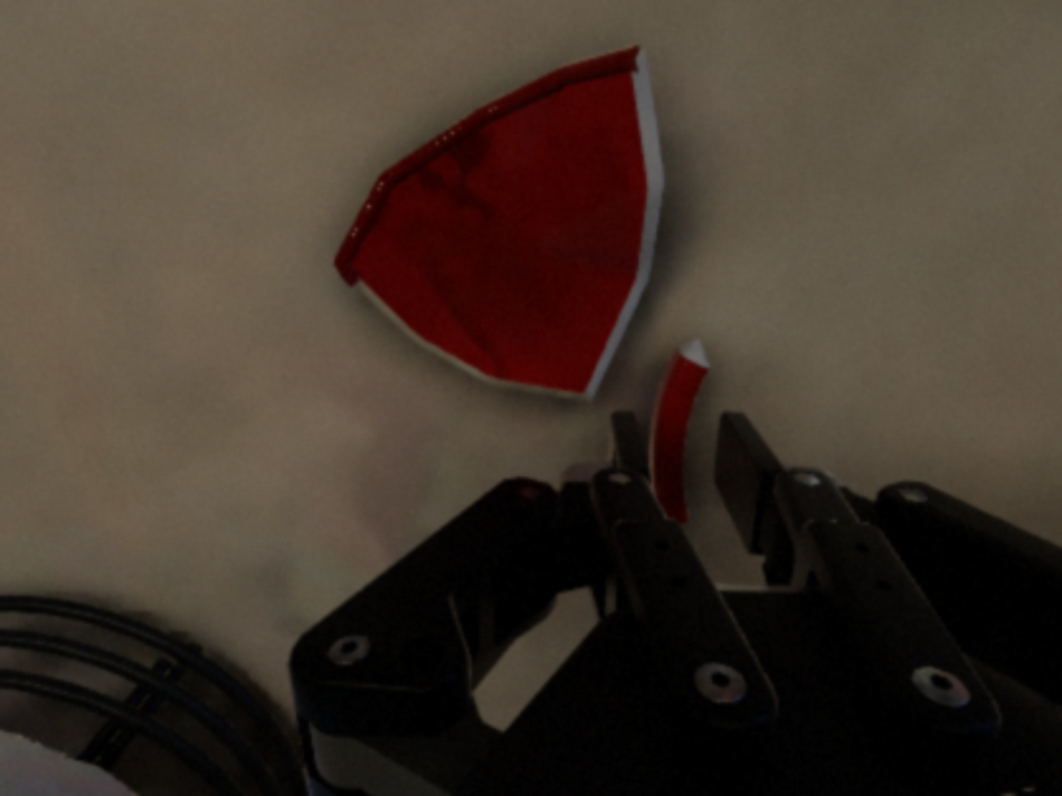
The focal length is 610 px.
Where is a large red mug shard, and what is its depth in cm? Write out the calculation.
Position in the image: (553, 262)
Endpoints: (448, 359), (601, 53)
Size in the image = sqrt((601 - 448)^2 + (359 - 53)^2) = 342 px
Actual size: about 8.3 cm
Distance from the camera = focal length * actual size / size in the image = 610 * 8.3 / 342 = 14.8 cm
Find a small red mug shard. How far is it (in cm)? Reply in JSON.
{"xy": [670, 475], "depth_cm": 17.2}
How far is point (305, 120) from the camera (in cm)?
15.5
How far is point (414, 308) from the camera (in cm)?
16.3
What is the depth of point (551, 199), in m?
0.15
